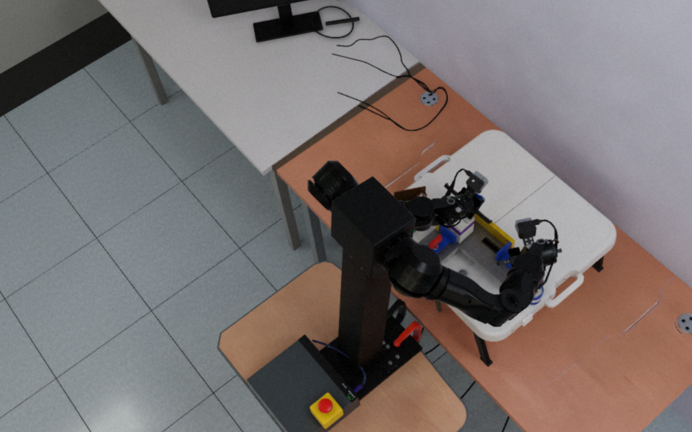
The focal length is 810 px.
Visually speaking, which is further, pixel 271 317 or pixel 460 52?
pixel 460 52

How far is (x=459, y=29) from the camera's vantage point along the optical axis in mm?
2651

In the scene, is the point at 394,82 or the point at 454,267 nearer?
the point at 454,267

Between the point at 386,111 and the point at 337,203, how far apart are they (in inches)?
45.77

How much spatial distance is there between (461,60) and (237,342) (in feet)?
3.930

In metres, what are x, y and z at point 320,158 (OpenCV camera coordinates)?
(-0.087, -0.198, 2.799)

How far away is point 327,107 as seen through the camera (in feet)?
9.547

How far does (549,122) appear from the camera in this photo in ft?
8.356

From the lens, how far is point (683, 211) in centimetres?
227.2

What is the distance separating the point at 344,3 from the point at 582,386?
67.33 inches

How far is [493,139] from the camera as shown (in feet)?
8.265

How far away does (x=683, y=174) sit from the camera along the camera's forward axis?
2.179m

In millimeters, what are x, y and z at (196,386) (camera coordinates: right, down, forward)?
(-583, 664, 3168)

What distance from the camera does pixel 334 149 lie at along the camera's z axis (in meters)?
2.814

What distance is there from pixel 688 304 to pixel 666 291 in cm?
7.2

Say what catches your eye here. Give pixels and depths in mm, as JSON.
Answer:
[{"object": "emergency stop box", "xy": [321, 410], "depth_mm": 2165}]

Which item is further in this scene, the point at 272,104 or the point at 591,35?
the point at 272,104

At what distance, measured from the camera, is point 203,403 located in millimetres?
3131
